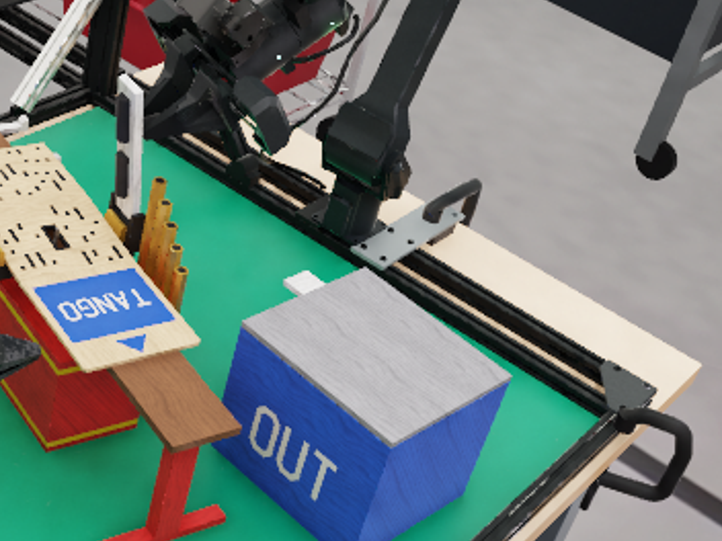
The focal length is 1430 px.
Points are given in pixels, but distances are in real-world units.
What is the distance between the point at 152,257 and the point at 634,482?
0.56m

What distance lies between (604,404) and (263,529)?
16.42 inches

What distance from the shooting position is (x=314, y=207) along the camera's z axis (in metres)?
1.62

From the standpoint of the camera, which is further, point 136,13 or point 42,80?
point 136,13

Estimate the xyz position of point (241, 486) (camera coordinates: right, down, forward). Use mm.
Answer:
(-106, 192, 1259)

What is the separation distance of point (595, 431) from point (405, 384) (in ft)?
1.01

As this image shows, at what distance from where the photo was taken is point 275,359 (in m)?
1.20

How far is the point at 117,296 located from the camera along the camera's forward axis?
1.20m

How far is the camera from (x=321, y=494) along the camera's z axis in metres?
1.21

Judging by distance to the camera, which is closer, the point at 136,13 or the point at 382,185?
the point at 382,185

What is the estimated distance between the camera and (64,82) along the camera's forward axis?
1.75 metres

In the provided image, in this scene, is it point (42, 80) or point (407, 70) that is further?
point (42, 80)

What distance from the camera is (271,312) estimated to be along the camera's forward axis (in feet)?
4.04

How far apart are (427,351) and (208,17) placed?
33.8 cm

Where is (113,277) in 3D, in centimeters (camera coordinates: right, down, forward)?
(-21.2, 0.6, 121.9)

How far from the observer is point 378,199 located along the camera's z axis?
1.57 metres

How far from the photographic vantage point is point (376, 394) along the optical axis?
117.6cm
